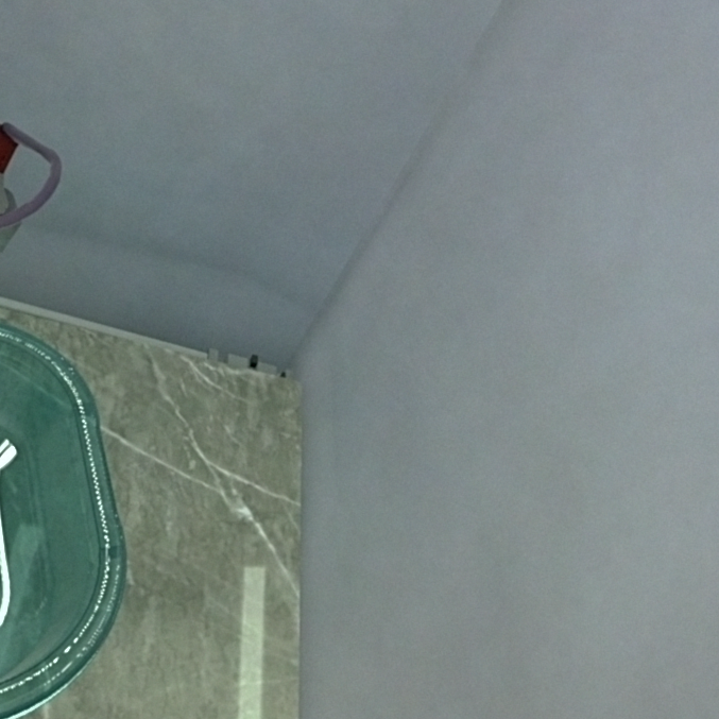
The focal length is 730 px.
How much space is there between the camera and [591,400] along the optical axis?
1.039 feet

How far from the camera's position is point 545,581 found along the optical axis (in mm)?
316

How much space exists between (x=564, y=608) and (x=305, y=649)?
27.7 centimetres

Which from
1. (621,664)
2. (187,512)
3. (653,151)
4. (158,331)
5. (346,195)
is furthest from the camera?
(158,331)

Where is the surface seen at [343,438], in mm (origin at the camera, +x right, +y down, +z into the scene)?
(-13, 59, 567)

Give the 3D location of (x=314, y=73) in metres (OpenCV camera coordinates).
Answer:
(-0.033, -0.213, 0.530)

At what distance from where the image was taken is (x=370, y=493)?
19.53 inches

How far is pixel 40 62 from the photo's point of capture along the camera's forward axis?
0.504 m

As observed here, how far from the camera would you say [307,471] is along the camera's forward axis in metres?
0.624

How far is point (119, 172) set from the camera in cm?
58.0

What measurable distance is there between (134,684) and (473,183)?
0.387 metres

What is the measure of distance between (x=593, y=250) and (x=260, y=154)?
324 millimetres

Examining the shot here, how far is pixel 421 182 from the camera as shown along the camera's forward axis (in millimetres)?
555

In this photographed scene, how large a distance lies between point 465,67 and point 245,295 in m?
0.292

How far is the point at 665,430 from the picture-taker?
27.6 centimetres

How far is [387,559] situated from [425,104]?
33.5cm

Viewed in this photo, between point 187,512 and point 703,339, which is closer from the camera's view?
point 703,339

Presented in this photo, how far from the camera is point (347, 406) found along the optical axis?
576mm

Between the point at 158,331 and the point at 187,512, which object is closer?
the point at 187,512

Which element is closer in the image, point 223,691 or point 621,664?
point 621,664

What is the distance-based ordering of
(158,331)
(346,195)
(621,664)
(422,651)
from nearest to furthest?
(621,664), (422,651), (346,195), (158,331)

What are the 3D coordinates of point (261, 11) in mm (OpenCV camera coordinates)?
(-68, -244, 491)

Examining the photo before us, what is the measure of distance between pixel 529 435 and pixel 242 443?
0.333m
